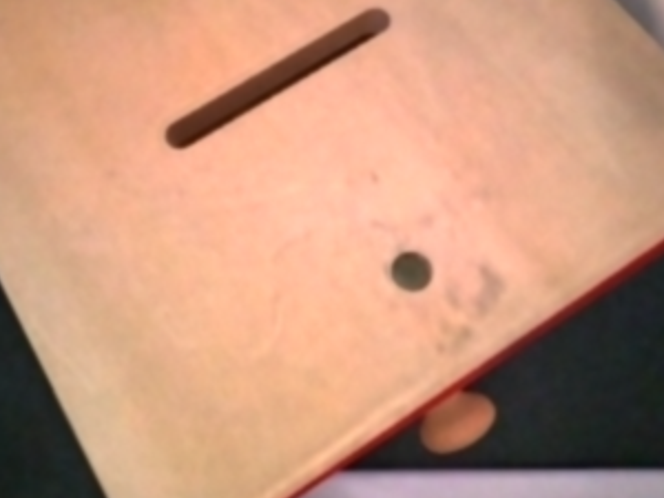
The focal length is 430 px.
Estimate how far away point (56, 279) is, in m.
0.091
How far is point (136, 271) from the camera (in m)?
0.090
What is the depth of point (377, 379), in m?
0.084
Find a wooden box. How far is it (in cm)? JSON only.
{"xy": [220, 322], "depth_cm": 8.7}
